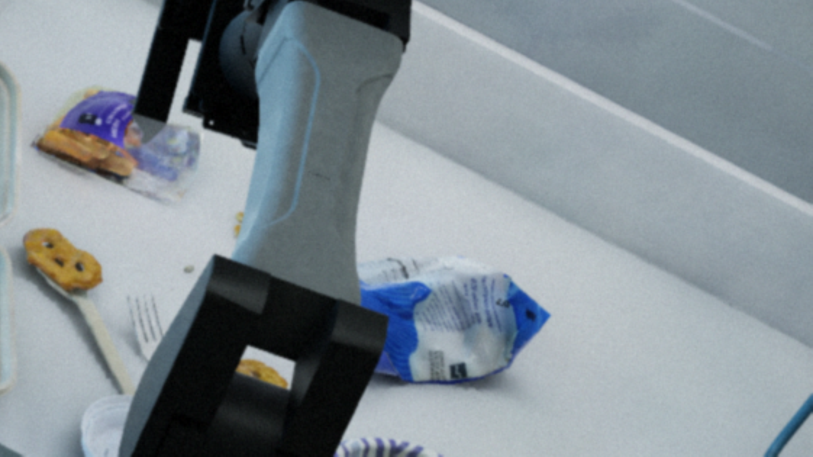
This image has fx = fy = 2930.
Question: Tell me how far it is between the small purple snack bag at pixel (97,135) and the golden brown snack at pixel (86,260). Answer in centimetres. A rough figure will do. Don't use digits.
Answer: Thirteen centimetres.

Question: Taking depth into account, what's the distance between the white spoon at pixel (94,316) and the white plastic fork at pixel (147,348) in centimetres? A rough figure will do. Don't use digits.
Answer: Four centimetres.

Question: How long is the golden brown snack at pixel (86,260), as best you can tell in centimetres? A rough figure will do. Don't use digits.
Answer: Six centimetres.

